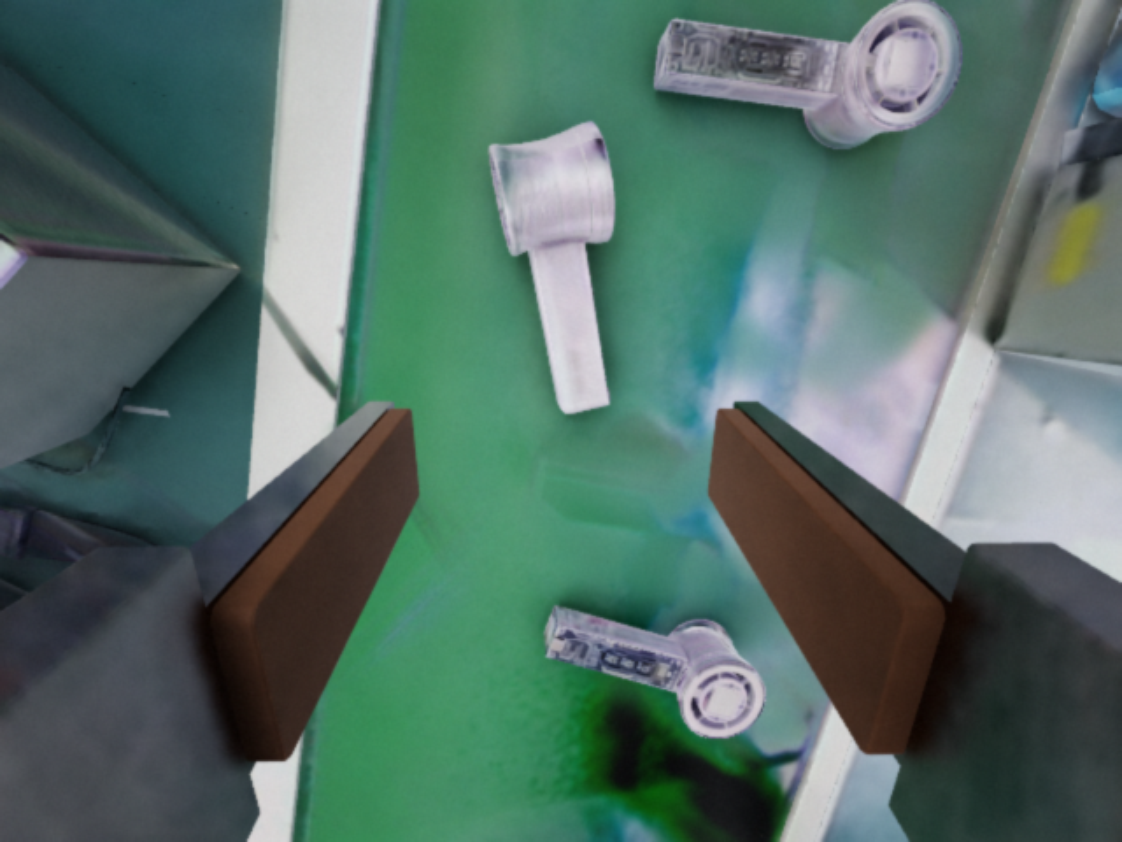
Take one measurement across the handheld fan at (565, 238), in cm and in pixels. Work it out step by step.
True size ~ 14.4 cm
Edges: (543, 138), (603, 406)
Size in the image = sqrt((603 - 543)**2 + (406 - 138)**2) = 275 px
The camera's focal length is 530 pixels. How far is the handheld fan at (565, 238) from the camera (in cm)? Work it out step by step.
Depth = focal length * true size / size in the image = 530 * 14.4 / 275 = 27.8 cm
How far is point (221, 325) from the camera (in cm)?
28.5
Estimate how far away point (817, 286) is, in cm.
35.2
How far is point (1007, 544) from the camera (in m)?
0.036
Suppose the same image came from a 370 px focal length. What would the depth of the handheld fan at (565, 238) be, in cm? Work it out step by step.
Depth = focal length * true size / size in the image = 370 * 14.4 / 275 = 19.4 cm
